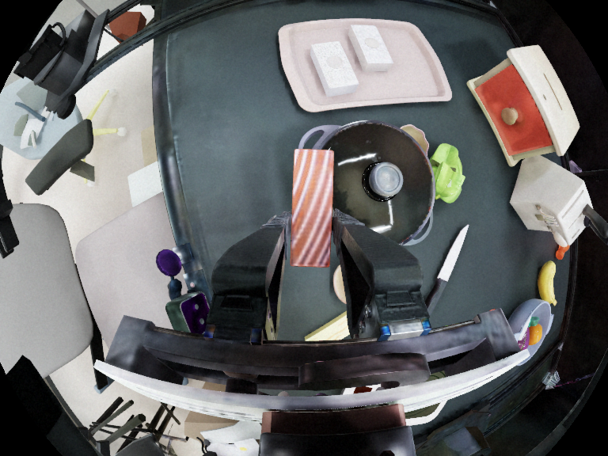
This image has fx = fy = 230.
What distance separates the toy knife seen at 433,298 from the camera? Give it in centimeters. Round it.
24 centimeters.
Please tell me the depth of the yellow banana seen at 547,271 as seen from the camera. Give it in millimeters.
238 millimeters.
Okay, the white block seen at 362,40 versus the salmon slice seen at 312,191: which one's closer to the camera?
The salmon slice.
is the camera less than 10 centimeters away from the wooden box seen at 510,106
No.
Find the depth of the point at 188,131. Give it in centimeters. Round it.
24 centimeters.
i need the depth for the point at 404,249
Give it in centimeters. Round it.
9 centimeters.
